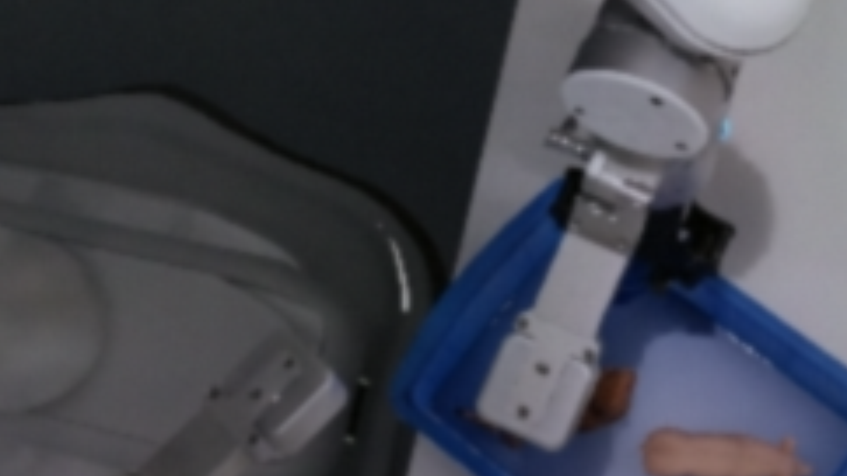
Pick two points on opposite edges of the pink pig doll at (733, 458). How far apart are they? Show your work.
True size ≈ 9.9 cm
Edges: (640, 450), (811, 466)
Size in pixels = √((811 − 640)² + (466 − 450)²) = 172 px
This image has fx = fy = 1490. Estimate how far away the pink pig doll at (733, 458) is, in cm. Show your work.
Depth = focal length × true size ÷ size in pixels = 1490 × 9.9 ÷ 172 = 85.8 cm
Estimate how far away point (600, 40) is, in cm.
55.3
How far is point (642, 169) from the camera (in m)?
0.609
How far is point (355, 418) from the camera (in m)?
1.588
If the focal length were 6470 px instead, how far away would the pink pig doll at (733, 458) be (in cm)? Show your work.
Depth = focal length × true size ÷ size in pixels = 6470 × 9.9 ÷ 172 = 372.4 cm
